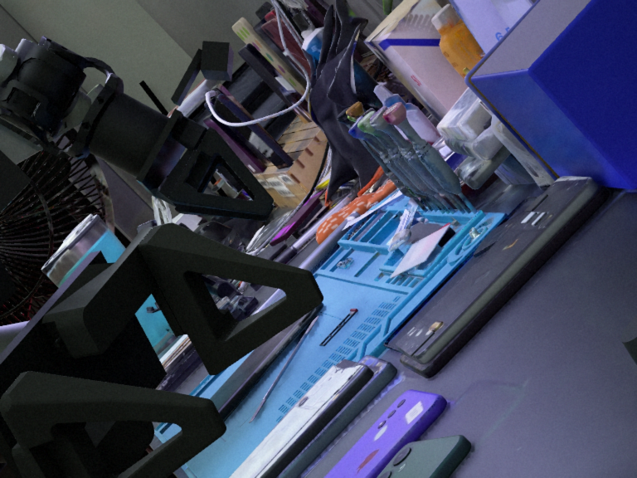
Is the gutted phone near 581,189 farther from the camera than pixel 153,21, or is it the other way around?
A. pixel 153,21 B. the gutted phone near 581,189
A.
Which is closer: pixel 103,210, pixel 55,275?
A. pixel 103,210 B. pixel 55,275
B.
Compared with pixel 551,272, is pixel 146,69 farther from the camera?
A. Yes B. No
A.
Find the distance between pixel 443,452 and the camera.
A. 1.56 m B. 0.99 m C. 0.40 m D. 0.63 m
B.
